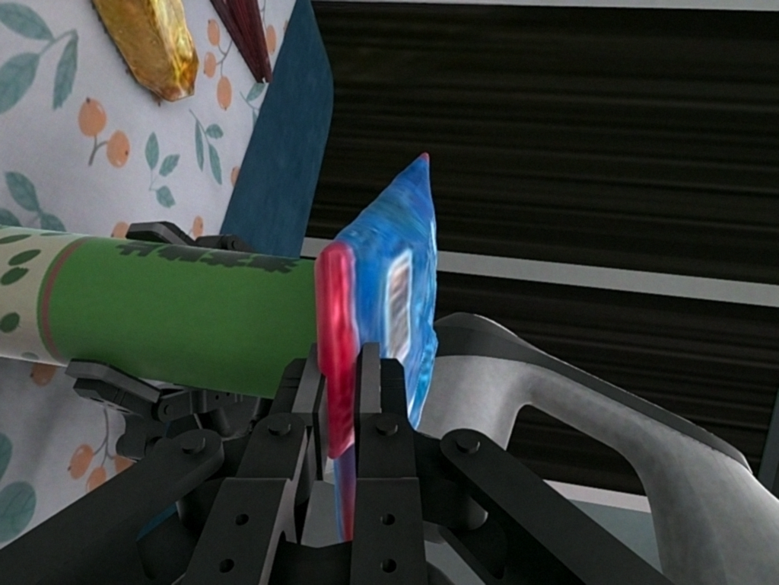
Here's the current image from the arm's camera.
Question: You're trying to reach the golden snack packet @ (140, 30). Move left or right? Answer in a sentence.
Answer: Aligning the TCP with the golden snack packet @ (140, 30) requires a shift to the left.

Question: How far should I advance the hand so its fingertips are level with the golden snack packet @ (140, 30)? No need to be exact. Answer in a sentence.
Answer: The axial distance from the jaws to the golden snack packet @ (140, 30) is 24 centimetres.

Question: Tell me the up/down offset of the golden snack packet @ (140, 30) relative to the end effector's line of sight in the wrist image. No need to be exact. Answer in a sentence.
Answer: In the end effector frame, the vertical misalignment between the approach axis and the golden snack packet @ (140, 30) is 10 centimetres up.

